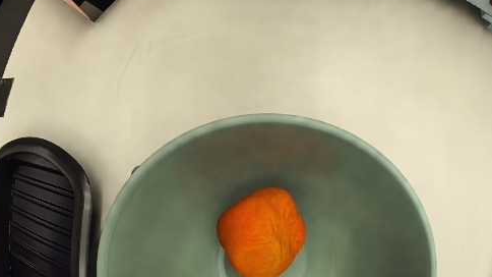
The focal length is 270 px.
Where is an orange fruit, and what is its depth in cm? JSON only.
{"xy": [262, 220], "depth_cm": 13.8}
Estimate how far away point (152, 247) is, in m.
0.142
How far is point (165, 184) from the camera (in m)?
0.129
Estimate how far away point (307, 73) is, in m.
0.207
